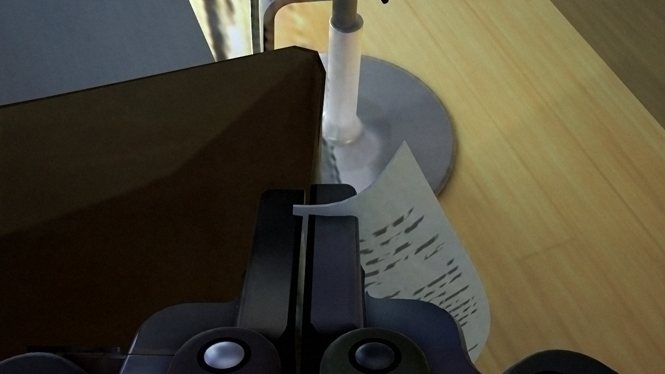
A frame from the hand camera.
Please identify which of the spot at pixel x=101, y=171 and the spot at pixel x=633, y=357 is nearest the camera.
spot at pixel x=101, y=171

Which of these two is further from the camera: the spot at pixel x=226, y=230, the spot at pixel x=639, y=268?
spot at pixel x=639, y=268

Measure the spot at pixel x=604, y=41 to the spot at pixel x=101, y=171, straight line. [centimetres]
187

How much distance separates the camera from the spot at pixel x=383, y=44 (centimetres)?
181

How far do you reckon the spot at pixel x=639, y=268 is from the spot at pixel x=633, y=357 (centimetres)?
19

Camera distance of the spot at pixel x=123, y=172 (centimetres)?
13

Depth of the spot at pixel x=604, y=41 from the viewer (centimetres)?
183

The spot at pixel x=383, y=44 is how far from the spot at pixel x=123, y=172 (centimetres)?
172

